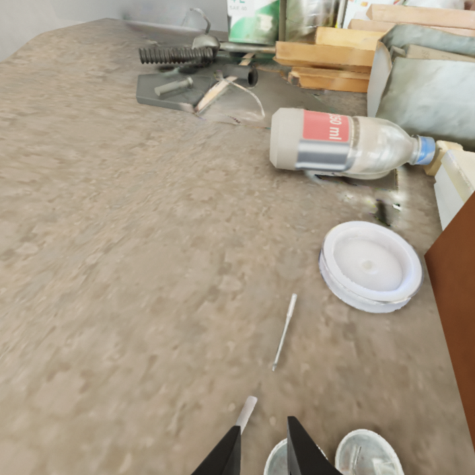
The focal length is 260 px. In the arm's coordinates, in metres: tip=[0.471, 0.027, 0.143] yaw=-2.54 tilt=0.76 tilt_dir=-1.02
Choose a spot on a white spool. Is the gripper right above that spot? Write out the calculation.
White spool: pixel (365, 276)
Where the gripper would land: (262, 447)
Gap right in the image ≈ 0.077 m
Gap up in the image ≈ 0.101 m
Image right, in the arm's axes = (cos(yaw), sin(yaw)) = (cos(-2.54), sin(-2.54)) = (-0.824, -0.566)
Image up, in the arm's axes = (-sin(yaw), cos(yaw)) = (0.566, -0.824)
Move = gap right · image right + gap up · image up = 0.077 · (-0.824, -0.566) + 0.101 · (0.566, -0.824) = (-0.006, -0.127) m
New position = tip + move = (0.471, 0.027) + (-0.006, -0.127) = (0.465, -0.100) m
Distance to move = √((-0.006)² + (-0.127)²) = 0.127 m
Lined up (within 0.02 m)? 0.127 ≥ 0.02, so no
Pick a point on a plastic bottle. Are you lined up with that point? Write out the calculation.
Plastic bottle: pixel (307, 134)
Where the gripper would land: (262, 447)
Gap right in the image ≈ 0.038 m
Gap up in the image ≈ 0.235 m
Image right, in the arm's axes = (cos(yaw), sin(yaw)) = (cos(-2.54), sin(-2.54)) = (-0.824, -0.566)
Image up, in the arm's axes = (-sin(yaw), cos(yaw)) = (0.566, -0.824)
Move = gap right · image right + gap up · image up = 0.038 · (-0.824, -0.566) + 0.235 · (0.566, -0.824) = (0.102, -0.215) m
New position = tip + move = (0.471, 0.027) + (0.102, -0.215) = (0.573, -0.188) m
Distance to move = √(0.102² + (-0.215)²) = 0.238 m
Lined up (within 0.02 m)? 0.238 ≥ 0.02, so no
